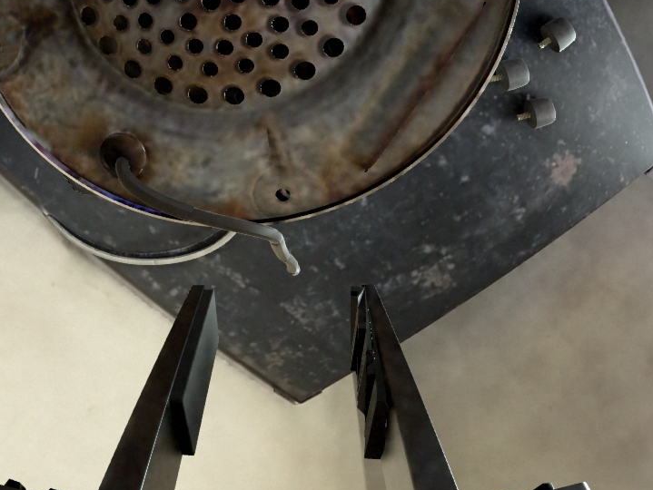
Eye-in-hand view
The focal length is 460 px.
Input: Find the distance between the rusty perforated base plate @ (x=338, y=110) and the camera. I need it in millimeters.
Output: 135
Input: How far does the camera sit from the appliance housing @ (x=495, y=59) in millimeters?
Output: 127
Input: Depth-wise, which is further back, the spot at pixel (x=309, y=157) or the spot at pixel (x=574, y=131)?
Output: spot at pixel (x=574, y=131)
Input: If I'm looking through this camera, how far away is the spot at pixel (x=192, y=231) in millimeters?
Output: 340
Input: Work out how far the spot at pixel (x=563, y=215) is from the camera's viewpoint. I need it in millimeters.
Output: 347
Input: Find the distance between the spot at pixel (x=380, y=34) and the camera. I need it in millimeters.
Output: 126
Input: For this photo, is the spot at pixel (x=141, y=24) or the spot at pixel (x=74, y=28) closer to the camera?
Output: spot at pixel (x=74, y=28)
